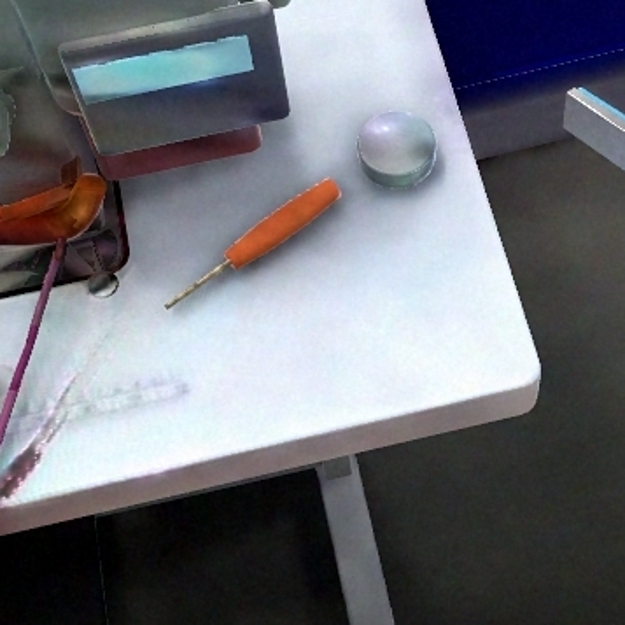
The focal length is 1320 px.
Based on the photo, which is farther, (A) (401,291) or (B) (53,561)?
(B) (53,561)

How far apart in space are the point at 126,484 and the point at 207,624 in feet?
2.381

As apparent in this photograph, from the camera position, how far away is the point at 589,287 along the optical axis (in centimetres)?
152.3

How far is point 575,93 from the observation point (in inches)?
25.08

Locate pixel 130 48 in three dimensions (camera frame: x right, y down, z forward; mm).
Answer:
(-86, -124, 621)

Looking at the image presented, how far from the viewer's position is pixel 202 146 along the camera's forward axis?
756 mm

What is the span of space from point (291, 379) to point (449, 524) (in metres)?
0.742

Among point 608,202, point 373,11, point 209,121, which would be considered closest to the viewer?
point 209,121

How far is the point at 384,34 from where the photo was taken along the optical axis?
2.657 feet

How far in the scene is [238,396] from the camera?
706 mm

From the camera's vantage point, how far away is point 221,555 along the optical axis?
55.72 inches

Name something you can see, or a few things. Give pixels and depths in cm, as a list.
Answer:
- orange screwdriver (289, 214): 73.6 cm
- round silvery tin (400, 147): 75.1 cm
- orange lever (62, 214): 70.1 cm

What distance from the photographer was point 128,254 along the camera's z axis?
753 mm

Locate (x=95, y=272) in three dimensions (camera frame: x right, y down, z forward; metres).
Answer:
(-0.122, -0.023, 0.747)

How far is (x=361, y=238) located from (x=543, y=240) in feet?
2.789

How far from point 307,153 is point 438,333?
141 mm

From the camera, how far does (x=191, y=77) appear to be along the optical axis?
0.648 meters

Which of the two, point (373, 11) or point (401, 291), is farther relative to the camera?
point (373, 11)
